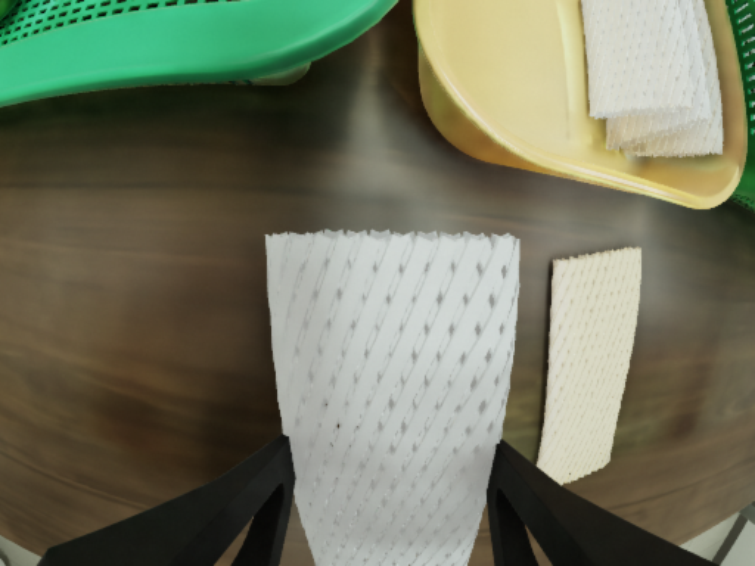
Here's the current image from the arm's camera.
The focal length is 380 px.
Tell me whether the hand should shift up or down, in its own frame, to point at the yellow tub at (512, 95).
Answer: Up
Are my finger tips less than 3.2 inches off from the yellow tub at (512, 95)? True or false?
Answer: False
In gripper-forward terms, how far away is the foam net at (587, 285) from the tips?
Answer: Approximately 8.4 centimetres
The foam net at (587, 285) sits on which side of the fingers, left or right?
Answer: Right
